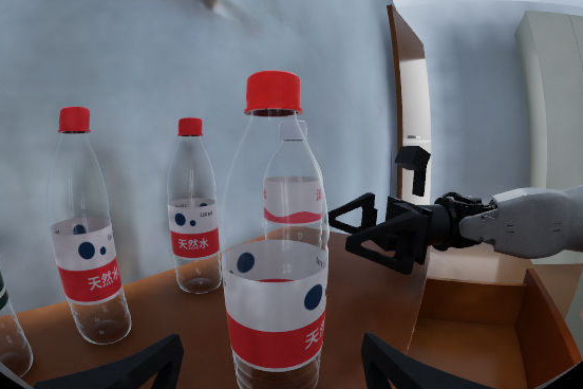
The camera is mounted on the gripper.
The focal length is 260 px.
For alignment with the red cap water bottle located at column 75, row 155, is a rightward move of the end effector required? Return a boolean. False
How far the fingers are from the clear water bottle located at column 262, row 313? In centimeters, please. About 2.1 centimetres
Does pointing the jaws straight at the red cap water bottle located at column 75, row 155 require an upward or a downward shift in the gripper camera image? Up
